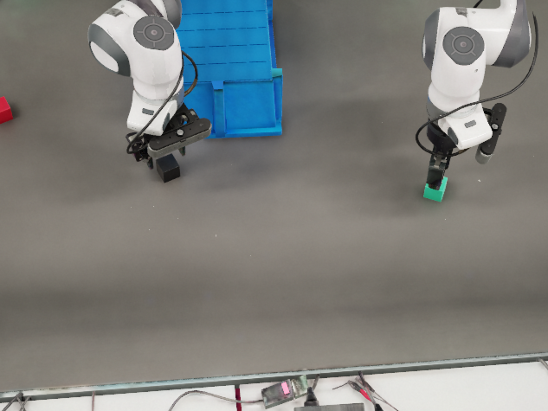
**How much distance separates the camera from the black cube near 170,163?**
Roughly 2.36 m

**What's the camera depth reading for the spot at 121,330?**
Roughly 2.19 m

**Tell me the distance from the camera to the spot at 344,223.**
Roughly 2.33 m

